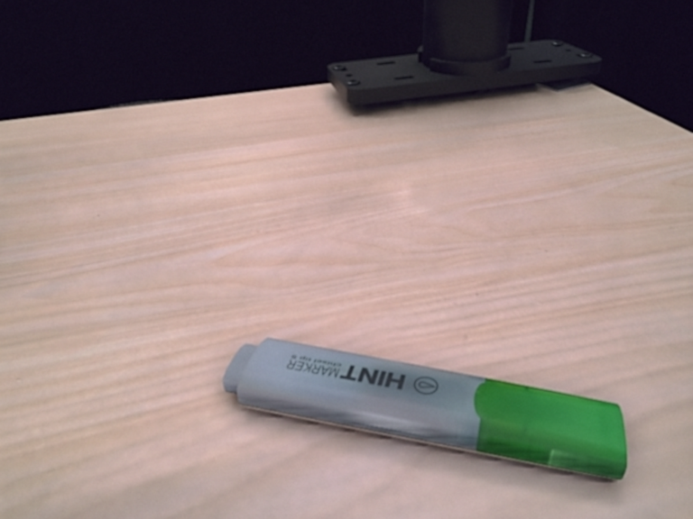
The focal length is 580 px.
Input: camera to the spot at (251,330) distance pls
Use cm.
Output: Roughly 22.1cm from the viewpoint.
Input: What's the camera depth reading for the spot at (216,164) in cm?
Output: It's 34.9cm away.
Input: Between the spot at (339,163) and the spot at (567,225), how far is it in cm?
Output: About 13.4cm apart.
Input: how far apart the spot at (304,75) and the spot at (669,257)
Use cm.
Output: ~180.0cm
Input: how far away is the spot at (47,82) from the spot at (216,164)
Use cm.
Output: They're about 162.8cm apart.
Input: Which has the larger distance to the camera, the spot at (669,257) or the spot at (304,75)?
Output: It's the spot at (304,75).
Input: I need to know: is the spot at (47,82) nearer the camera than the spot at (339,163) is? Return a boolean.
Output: False
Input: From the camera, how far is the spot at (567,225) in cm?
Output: I'd estimate 27.6cm.
